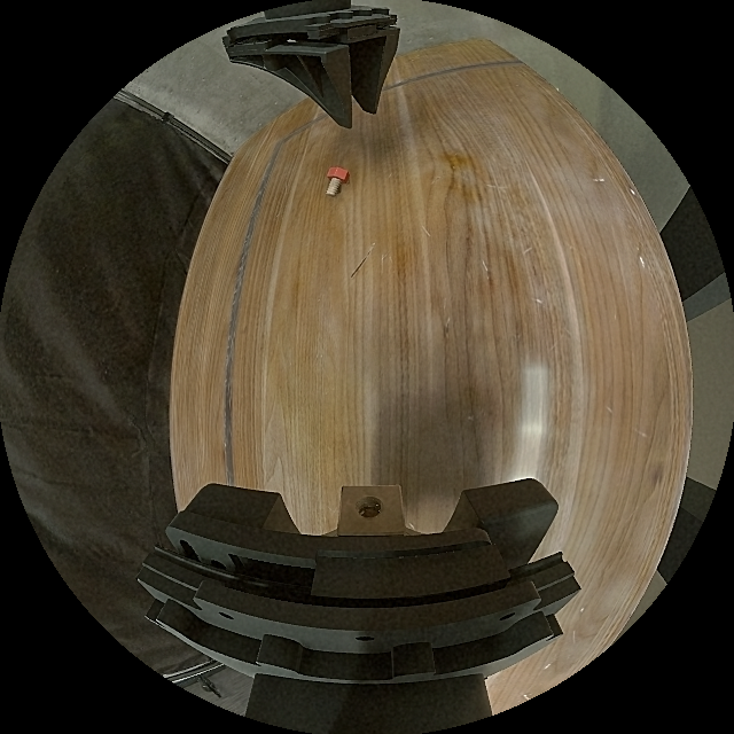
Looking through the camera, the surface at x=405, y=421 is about 0.181 m away.
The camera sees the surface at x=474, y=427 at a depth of 0.157 m.
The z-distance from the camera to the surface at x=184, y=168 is 0.409 m.
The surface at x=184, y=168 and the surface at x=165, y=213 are 0.169 m apart.
